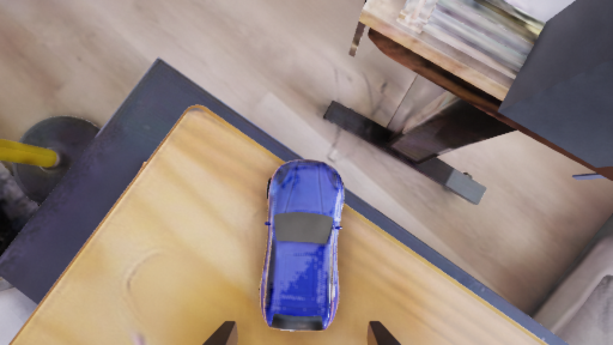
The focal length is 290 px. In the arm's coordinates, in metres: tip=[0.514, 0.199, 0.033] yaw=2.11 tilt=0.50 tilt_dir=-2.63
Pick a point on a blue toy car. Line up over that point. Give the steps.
Blue toy car: pixel (313, 255)
Where the gripper would land: (302, 314)
Gap right in the picture ≈ 0.004 m
Gap up in the picture ≈ 0.027 m
Picture right, in the arm's axes = (cos(yaw), sin(yaw)) = (cos(2.11), sin(2.11)) = (-0.513, 0.858)
Picture up, in the arm's axes = (-sin(yaw), cos(yaw)) = (-0.858, -0.513)
Move = gap right · picture right + gap up · picture up = 0.004 · (-0.513, 0.858) + 0.027 · (-0.858, -0.513) = (-0.025, -0.010) m
Goal = tip + move = (0.514, 0.199) + (-0.025, -0.010) = (0.489, 0.189) m
Length of the move = √((-0.025)² + (-0.010)²) = 0.027 m
Lined up to begin with (within 0.02 m)? 0.027 ≥ 0.02, so no
